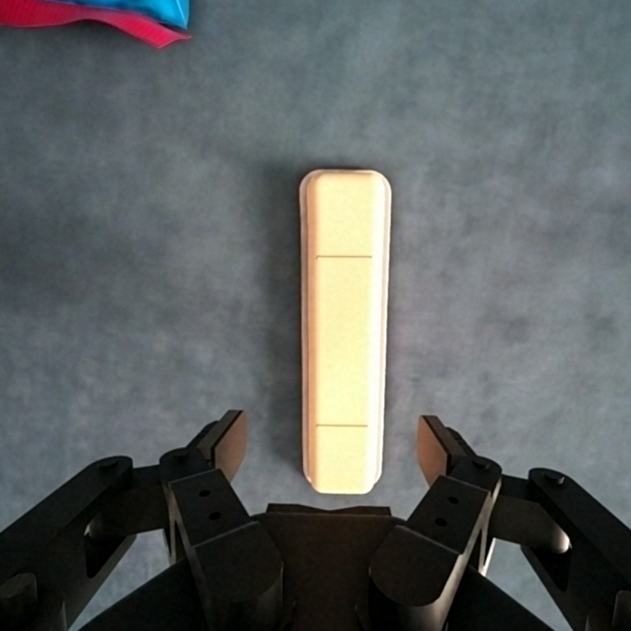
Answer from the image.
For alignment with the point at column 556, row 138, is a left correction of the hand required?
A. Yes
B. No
B
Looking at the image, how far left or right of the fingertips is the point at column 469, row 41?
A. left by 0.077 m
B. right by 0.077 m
B
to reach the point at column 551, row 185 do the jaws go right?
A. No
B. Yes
B
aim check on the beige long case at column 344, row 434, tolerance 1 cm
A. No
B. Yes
A
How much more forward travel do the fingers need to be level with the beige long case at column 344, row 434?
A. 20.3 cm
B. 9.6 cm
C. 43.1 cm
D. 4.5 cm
D
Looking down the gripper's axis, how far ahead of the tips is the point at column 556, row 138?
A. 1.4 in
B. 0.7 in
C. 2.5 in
C
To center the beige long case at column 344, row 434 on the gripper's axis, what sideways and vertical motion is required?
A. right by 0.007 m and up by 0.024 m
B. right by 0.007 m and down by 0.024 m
B
